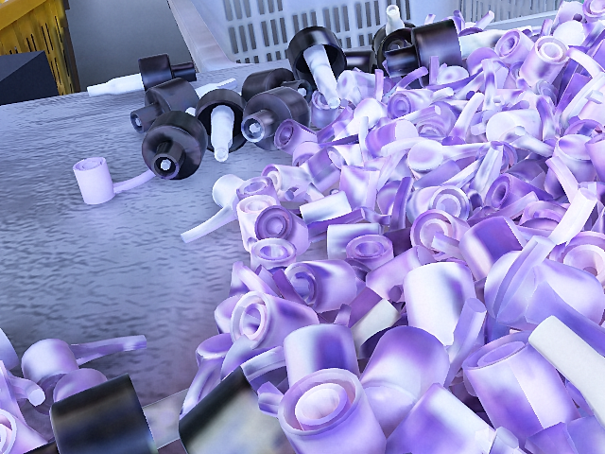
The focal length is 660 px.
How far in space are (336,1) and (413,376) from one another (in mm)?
1262

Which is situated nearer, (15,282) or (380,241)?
(380,241)

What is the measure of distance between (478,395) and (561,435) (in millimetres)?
17

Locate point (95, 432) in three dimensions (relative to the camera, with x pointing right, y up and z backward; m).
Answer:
(-0.048, -0.048, -0.152)

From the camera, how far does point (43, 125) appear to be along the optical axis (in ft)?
1.45

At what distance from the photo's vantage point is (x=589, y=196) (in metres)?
0.15

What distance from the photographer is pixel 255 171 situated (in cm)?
33.2

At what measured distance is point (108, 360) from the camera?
0.22 metres

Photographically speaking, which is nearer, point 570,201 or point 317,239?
point 570,201

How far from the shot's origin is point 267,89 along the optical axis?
1.178ft

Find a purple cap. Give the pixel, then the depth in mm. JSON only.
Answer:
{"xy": [553, 49], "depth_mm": 289}

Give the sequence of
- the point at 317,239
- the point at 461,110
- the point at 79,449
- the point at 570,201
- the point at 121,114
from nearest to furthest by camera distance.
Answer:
1. the point at 79,449
2. the point at 570,201
3. the point at 317,239
4. the point at 461,110
5. the point at 121,114

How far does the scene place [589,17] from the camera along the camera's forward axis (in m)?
0.30

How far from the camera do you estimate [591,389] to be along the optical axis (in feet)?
0.36

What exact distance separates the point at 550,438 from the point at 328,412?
0.130 ft

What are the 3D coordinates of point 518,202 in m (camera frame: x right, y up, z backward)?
(0.069, 0.008, -0.208)

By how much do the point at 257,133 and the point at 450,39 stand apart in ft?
0.34

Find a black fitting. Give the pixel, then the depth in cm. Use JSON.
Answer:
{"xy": [163, 67], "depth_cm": 43.2}

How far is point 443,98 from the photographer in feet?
0.99
